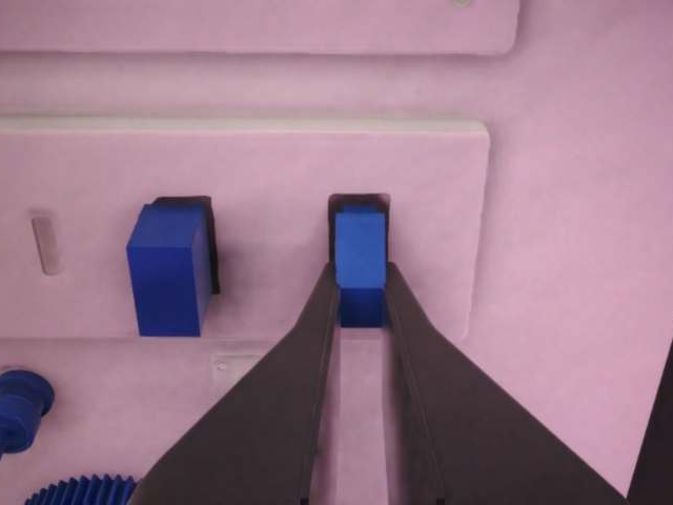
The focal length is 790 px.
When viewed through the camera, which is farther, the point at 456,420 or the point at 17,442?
the point at 17,442

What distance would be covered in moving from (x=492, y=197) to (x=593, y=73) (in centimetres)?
3.2

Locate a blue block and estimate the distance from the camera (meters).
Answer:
[365, 297], 0.146 meters

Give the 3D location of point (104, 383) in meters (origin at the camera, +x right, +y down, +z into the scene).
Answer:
(-0.057, 0.032, 0.195)

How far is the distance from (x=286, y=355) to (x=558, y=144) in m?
0.076

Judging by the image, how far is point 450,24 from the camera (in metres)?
0.139

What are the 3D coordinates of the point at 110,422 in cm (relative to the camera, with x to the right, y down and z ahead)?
(-5.7, 4.3, 20.2)

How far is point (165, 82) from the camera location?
15.4 cm

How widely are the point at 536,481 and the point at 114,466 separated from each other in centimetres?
14.7

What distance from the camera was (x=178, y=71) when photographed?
0.500 ft

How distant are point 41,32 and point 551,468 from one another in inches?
4.37

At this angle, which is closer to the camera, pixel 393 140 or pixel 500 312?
pixel 393 140

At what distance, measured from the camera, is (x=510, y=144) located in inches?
6.32

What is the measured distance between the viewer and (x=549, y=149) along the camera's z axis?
0.528ft

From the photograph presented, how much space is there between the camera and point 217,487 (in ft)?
0.300

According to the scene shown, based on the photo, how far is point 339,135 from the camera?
15.0 centimetres

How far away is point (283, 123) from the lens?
15.3cm

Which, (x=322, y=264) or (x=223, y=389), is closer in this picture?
(x=322, y=264)

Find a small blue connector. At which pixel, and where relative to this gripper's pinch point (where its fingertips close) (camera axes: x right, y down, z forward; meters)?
(13, 411), offset (-0.079, 0.029, 0.024)
